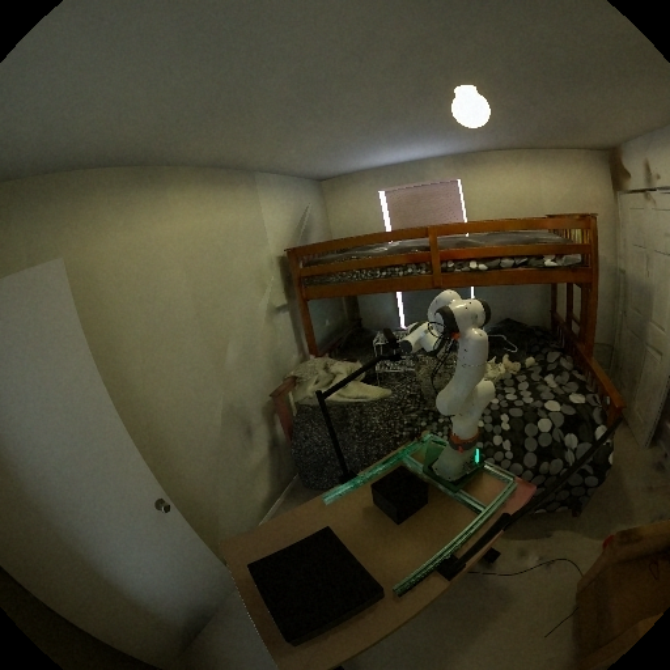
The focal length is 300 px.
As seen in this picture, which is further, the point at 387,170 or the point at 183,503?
the point at 387,170

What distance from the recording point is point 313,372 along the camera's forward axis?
6.586ft

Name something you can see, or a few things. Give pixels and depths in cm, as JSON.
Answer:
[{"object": "dark speckled mound", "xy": [518, 339], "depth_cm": 193.9}]

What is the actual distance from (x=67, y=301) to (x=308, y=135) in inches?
56.98

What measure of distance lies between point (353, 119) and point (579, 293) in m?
2.535

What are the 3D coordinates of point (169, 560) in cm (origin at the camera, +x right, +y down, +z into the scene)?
(-81.6, 111.3, 100.3)

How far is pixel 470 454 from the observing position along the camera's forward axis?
1084 mm

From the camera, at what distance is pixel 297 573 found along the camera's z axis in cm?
76.7

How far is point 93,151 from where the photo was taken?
0.741 meters

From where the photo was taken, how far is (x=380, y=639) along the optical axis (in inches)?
21.72

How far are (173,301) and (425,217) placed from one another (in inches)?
89.09

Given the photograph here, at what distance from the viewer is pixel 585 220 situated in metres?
1.191

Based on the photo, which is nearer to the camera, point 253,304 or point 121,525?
point 121,525

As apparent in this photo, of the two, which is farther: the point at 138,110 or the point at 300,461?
the point at 300,461

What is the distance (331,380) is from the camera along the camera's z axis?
6.263 feet

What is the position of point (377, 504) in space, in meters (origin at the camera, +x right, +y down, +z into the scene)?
(0.177, 0.706, 1.091)

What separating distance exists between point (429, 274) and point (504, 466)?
121.3 cm

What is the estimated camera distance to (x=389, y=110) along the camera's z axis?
118.5 cm
